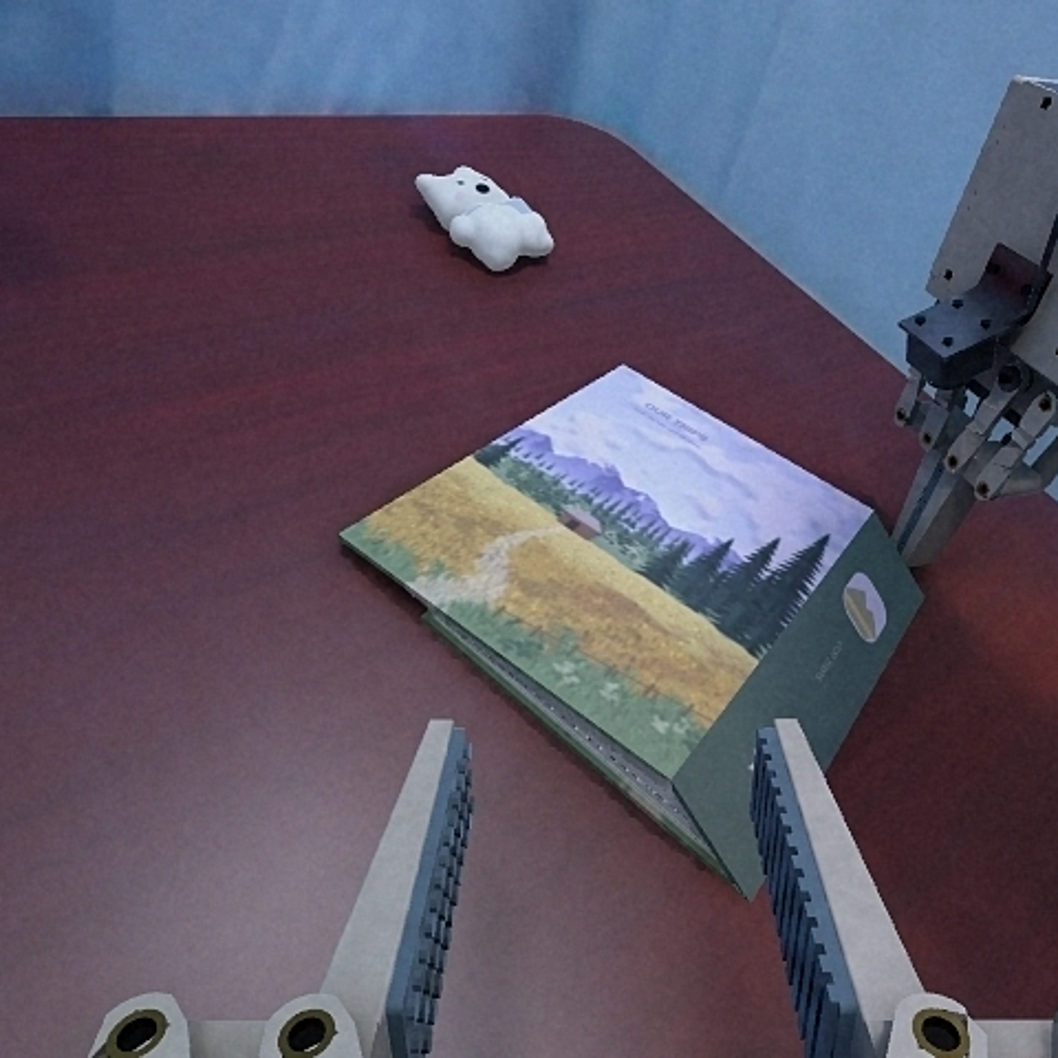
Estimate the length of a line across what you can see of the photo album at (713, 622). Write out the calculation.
True span ≈ 18.1 cm
Edge pixels: (499, 438), (846, 736)
Span in the image = √((846 − 499)² + (736 − 438)²) = 457 px
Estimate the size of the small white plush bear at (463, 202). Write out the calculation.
True span ≈ 7.1 cm
Edge pixels: (426, 174), (534, 255)
Span in the image = √((534 − 426)² + (255 − 174)²) = 135 px
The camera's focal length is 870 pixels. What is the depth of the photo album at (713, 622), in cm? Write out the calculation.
Distance = focal length × true span / span in the image = 870 × 18.1 / 457 = 34.5 cm
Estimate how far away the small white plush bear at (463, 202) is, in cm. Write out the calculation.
Distance = focal length × true span / span in the image = 870 × 7.1 / 135 = 45.8 cm
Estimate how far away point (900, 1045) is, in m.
0.093
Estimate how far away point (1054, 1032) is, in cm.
9.8
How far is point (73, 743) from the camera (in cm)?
23.4
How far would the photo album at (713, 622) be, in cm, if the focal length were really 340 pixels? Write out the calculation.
Distance = focal length × true span / span in the image = 340 × 18.1 / 457 = 13.5 cm
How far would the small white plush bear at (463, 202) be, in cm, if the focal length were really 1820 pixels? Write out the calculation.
Distance = focal length × true span / span in the image = 1820 × 7.1 / 135 = 95.7 cm
